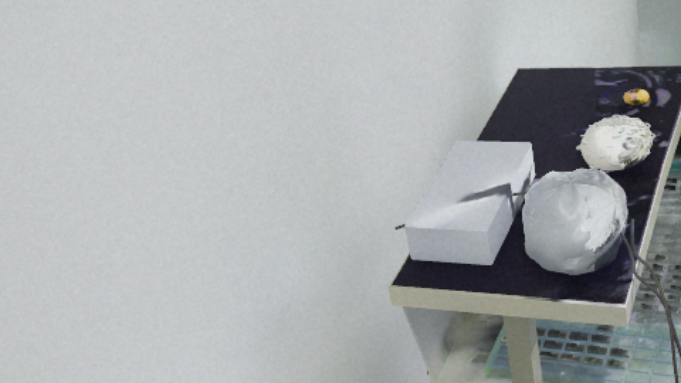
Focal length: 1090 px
Input: For this photo, is the spot at pixel x=663, y=34 or the white box located at x=480, y=226 closer to the camera?
Output: white box located at x=480, y=226
Input: The spot at pixel x=663, y=34 is how far from the white box located at x=480, y=226? In m, please. Number only.
Output: 2.07
Input: Please determine how far apart the spot at pixel x=439, y=219 and the spot at pixel x=622, y=118 are. In m, please. Number only.
Output: 0.42
Input: Give the 3D distance separating the spot at pixel x=507, y=209 and the spot at pixel x=511, y=196. In m, please. Number only.
Output: 0.03
Input: Checking: how far is the spot at pixel x=507, y=209 from my camera right now? In m, please. Number only.
Output: 1.66
Input: Estimate the distance from the camera to the spot at pixel x=622, y=118. In m, please. Number only.
Output: 1.83
